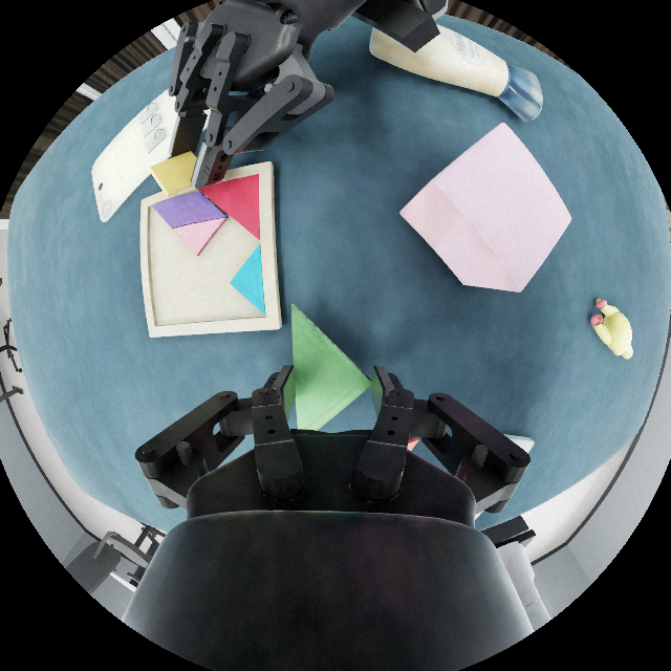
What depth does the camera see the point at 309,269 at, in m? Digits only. 0.163
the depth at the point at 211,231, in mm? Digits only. 148
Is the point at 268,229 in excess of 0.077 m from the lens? Yep.
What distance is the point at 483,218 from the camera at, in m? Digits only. 0.091
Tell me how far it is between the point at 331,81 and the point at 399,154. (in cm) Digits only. 9.2
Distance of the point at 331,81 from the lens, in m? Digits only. 0.123
